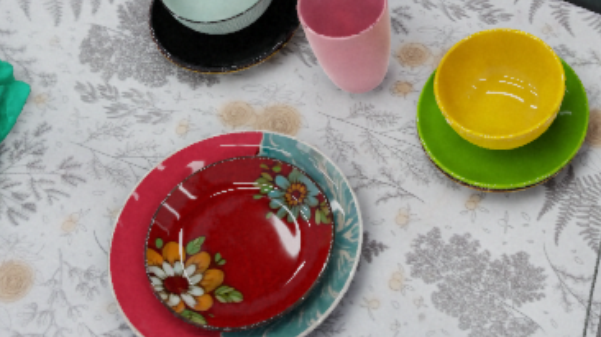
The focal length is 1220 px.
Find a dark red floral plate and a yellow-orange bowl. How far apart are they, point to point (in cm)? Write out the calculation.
Dark red floral plate: at (202, 263), depth ≈ 102.1 cm
Yellow-orange bowl: at (524, 81), depth ≈ 107.5 cm
Offset in the image plane ≈ 31.5 cm
Depth offset = 107.5 − 102.1 = 5.4 cm
Distance = √(offset in the image plane² + depth offset²) = √(31.5² + 5.4²) = 32.0 cm
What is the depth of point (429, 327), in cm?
99.1
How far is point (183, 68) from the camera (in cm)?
115.3
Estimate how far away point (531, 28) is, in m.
1.140
